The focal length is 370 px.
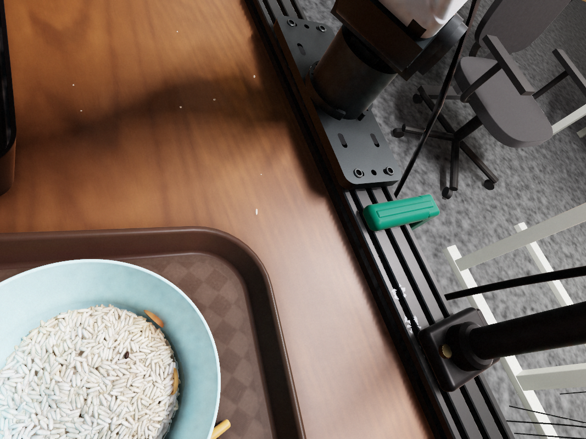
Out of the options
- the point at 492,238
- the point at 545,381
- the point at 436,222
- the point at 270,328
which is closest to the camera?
the point at 270,328

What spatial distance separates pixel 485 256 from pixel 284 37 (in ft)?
4.263

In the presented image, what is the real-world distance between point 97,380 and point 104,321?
3.0 centimetres

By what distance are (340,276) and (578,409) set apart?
5.804ft

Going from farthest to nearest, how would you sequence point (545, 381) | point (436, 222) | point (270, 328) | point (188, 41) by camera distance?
point (436, 222)
point (545, 381)
point (188, 41)
point (270, 328)

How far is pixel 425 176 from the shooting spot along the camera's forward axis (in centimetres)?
171.6

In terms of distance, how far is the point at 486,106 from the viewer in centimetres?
144.7

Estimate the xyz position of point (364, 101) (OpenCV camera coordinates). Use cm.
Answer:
(6.4, -10.5, 32.6)

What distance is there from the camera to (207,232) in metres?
0.250

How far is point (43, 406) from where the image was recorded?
17.7 cm

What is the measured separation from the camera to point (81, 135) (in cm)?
26.0

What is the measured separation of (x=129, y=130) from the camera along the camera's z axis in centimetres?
27.9

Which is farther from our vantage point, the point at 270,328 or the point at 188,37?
the point at 188,37

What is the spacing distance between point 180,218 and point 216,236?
1.33 inches

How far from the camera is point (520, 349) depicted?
0.789 feet

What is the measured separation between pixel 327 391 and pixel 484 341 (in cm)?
11.7

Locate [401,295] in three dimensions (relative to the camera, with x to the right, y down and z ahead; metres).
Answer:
(0.090, 0.063, 0.301)

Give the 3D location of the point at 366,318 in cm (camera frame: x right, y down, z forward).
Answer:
(6.0, 8.0, 29.8)

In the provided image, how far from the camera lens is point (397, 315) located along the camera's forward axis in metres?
0.290

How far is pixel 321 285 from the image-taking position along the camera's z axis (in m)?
0.293

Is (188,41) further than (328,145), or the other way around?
(188,41)

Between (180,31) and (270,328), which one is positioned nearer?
(270,328)

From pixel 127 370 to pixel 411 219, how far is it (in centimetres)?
24.9
